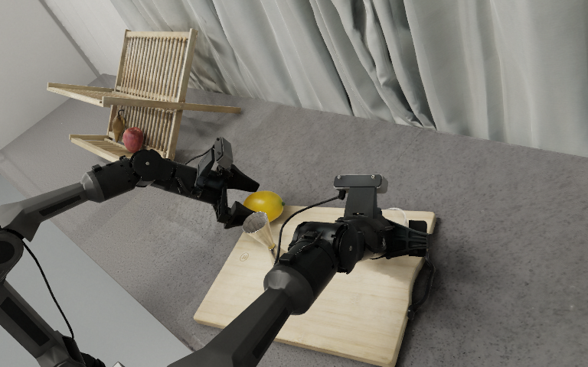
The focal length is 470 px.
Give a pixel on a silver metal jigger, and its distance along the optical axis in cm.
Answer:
(257, 223), 80.2 cm

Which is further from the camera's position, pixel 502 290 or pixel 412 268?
pixel 412 268

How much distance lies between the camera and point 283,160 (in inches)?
43.65

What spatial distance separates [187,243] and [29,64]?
150.6 centimetres

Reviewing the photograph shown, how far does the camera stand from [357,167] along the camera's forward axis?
3.221 feet

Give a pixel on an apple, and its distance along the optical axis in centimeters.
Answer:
(129,137), 132.0 centimeters

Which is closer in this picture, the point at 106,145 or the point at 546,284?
the point at 546,284

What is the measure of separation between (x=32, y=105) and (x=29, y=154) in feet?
1.18

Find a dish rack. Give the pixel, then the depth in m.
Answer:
(93, 96), 1.227 m

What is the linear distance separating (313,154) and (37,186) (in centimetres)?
104.7

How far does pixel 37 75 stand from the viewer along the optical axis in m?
2.06

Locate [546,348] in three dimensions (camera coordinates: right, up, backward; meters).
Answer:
(0.315, -0.206, -0.585)

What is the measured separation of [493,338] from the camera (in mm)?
619

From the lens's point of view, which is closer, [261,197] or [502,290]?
[502,290]

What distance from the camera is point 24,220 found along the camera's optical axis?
0.71m

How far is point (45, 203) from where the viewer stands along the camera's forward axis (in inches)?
28.90

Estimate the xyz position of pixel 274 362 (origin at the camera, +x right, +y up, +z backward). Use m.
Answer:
(-0.030, -0.277, -0.726)

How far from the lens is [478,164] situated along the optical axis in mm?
853

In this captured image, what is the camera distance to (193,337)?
0.83m

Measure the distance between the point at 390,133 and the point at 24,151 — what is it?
1.56 metres
